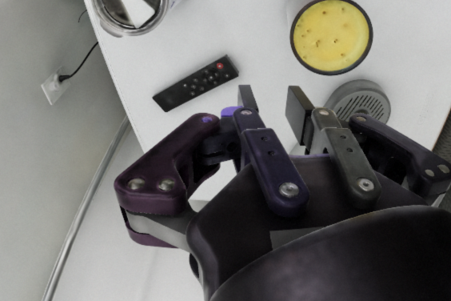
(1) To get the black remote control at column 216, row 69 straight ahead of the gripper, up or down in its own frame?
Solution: down
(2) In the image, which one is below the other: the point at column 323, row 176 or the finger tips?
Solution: the point at column 323, row 176
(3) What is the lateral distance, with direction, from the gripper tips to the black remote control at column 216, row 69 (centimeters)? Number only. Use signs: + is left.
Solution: 3.0
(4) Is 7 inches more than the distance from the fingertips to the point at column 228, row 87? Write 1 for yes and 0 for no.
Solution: 0
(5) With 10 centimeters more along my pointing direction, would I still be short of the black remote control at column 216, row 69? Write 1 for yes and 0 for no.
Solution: 1
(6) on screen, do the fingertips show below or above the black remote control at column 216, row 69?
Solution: below
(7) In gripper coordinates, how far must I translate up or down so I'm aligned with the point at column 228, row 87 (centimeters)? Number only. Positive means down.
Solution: 9.2
